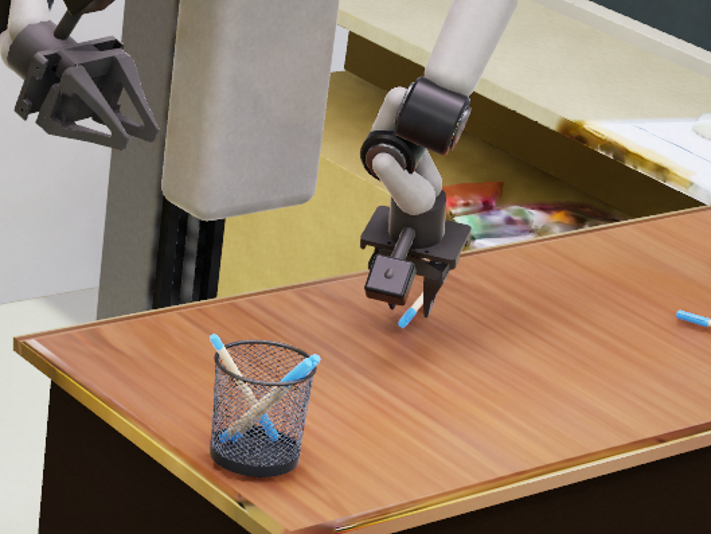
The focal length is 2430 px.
What is the depth value of the spot at pixel (215, 440)? 7.2 ft
Depth reading at the black mesh pen holder @ (278, 459)? 7.2 ft
which one is more distant the multicoloured packet @ (496, 225) or the spot at pixel (74, 433) The multicoloured packet @ (496, 225)
How far off is the spot at pixel (78, 158) from whoever took this picture? 14.1 ft
i need the depth for the spot at pixel (387, 172) 7.9 ft
how far is the multicoloured packet @ (496, 225) from the black mesh pen holder @ (278, 459) in real life 4.4 ft
Depth reading at the spot at pixel (239, 382)? 7.2 ft
Depth to the spot at pixel (170, 472), please. 7.4 ft
